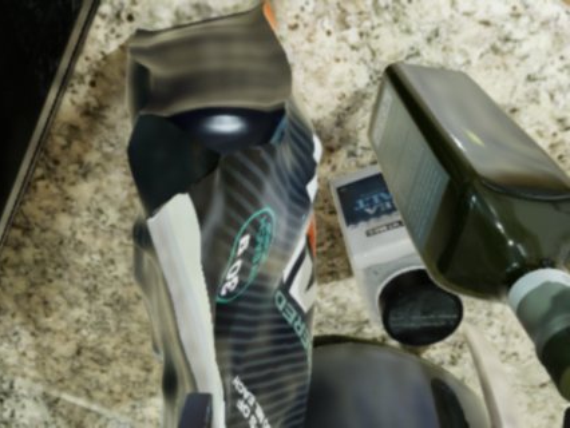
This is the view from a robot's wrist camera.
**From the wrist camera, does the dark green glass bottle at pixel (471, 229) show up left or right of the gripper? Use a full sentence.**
Relative to the end effector, the dark green glass bottle at pixel (471, 229) falls on the right.

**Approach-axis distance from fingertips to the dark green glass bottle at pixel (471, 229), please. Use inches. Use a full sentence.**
The remaining forward travel before the fingers are even with the dark green glass bottle at pixel (471, 229) is 5.9 in.

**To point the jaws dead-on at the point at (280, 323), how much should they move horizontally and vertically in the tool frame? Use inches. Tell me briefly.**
Move 0.7 in left and 1.9 in down.

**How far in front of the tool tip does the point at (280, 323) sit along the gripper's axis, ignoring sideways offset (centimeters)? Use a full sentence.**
The forward distance from the fingertips along the gripper's axis to the point at (280, 323) is 22.3 cm.

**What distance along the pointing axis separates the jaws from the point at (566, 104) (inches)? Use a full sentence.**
Counting only the direction the gripper points, the point at (566, 104) is ahead of the jaw tips by 14.4 in.

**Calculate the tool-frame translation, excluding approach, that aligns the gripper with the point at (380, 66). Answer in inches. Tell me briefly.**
Move the gripper 2.6 in right and 5.1 in up.

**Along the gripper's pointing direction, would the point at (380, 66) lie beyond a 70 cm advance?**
No

